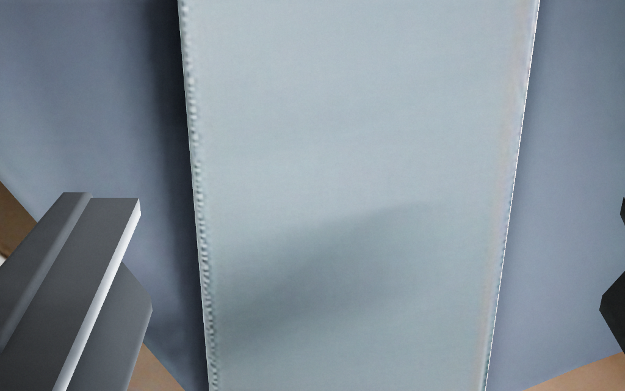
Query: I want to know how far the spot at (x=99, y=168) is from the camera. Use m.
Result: approximately 0.180 m
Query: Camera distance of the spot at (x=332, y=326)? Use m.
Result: approximately 0.186 m
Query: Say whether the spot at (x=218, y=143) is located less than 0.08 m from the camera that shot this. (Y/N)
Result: N
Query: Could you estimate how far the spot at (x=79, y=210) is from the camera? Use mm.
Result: approximately 111 mm
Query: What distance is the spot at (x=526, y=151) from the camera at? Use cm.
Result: approximately 17.7 cm
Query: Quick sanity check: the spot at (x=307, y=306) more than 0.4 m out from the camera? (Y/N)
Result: N
